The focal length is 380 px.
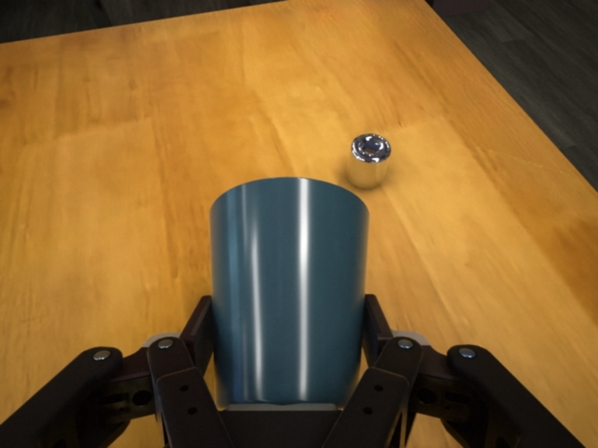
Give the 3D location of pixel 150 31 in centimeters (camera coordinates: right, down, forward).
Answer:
(-14.8, -19.2, 38.1)

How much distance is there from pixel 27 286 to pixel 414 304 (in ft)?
0.768

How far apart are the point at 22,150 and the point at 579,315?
398 millimetres

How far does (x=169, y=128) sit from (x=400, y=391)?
0.895 feet

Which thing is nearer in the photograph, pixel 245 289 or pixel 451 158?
pixel 245 289

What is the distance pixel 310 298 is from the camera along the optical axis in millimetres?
137

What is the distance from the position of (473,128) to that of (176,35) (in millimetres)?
292

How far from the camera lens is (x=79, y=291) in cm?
23.0

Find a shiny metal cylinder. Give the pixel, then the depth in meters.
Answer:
(367,163), 0.250 meters

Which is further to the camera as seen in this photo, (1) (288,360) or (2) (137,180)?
(2) (137,180)

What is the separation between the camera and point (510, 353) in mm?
210

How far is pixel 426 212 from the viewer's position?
10.27 inches

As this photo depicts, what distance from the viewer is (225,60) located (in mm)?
354

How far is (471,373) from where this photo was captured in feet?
0.362

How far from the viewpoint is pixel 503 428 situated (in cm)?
9.6

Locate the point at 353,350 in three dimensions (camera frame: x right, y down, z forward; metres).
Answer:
(0.020, 0.047, 0.143)

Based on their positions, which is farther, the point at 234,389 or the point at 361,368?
the point at 361,368

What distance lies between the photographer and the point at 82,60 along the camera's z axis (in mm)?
355
